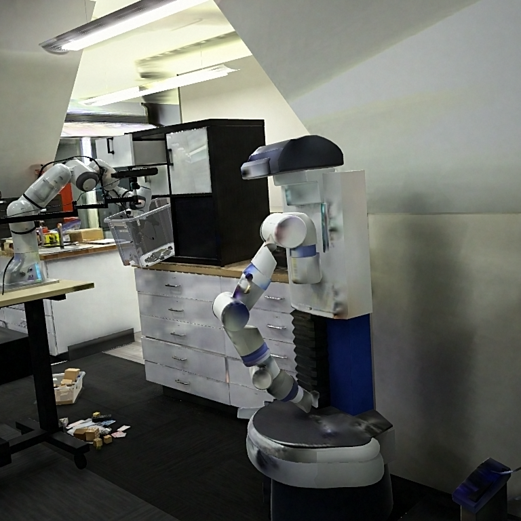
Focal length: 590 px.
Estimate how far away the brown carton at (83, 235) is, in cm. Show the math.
True size ≈ 35.4 cm
Endpoints: (65, 237), (103, 233)
Size in pixels = sqrt((103 - 65)^2 + (237 - 233)^2) = 38 px
Depth = focal length * true size / size in pixels = 590 * 35.4 / 38 = 549.6 cm
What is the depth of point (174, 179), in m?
3.267
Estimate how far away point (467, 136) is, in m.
2.111
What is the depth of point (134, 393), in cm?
382.8
